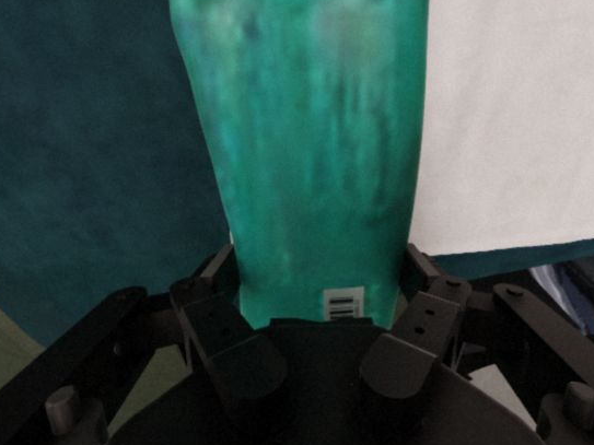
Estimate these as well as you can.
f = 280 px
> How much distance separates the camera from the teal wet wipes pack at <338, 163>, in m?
0.105 m.
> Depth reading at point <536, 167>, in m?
0.167 m.
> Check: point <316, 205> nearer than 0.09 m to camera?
Nope.
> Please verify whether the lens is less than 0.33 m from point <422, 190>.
Yep.
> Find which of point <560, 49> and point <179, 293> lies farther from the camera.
Point <560, 49>.
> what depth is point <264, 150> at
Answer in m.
0.104 m.
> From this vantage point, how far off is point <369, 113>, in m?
0.097 m.
